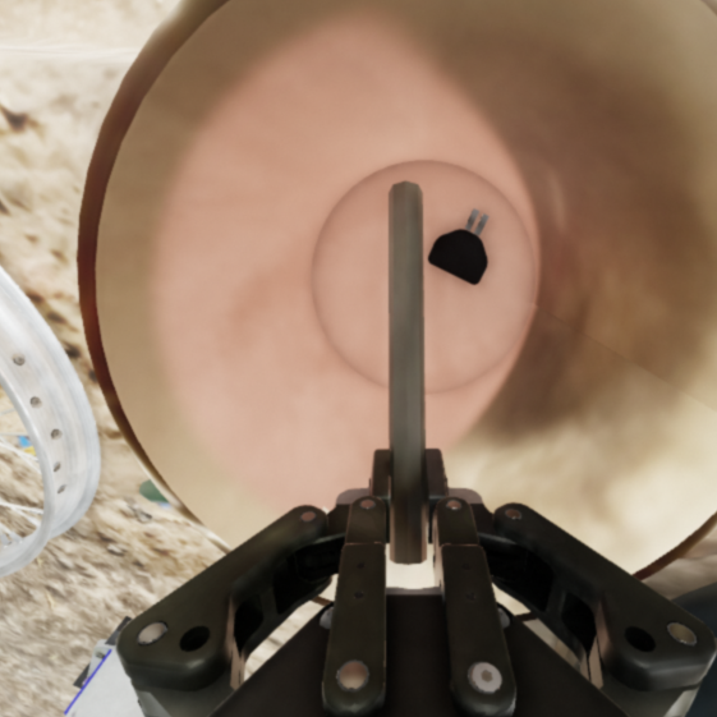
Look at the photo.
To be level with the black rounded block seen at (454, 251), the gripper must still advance 13.7 cm.
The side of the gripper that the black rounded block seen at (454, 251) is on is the right.
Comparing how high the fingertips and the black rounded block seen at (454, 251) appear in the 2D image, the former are lower.
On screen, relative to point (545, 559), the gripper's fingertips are higher.
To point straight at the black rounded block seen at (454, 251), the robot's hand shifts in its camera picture up.
